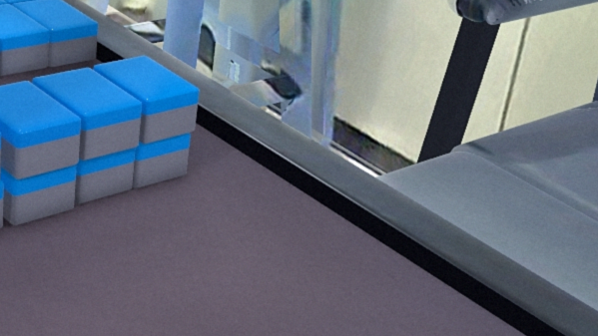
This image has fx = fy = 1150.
The camera's distance to point column 146, row 181 comes out to 63.2 centimeters.
The z-distance from the camera to point column 167, row 170 is 63.9 centimeters.
The distance separating point column 20, row 29 and point column 14, row 53 is roughly 1.6 centimeters.
The camera's distance to point column 101, row 142 comes out to 59.5 centimeters.
Of the two, point column 98, row 103 and point column 14, row 53, the farther is point column 14, row 53.
The camera sees point column 78, row 166 at a depth of 59.6 centimeters.
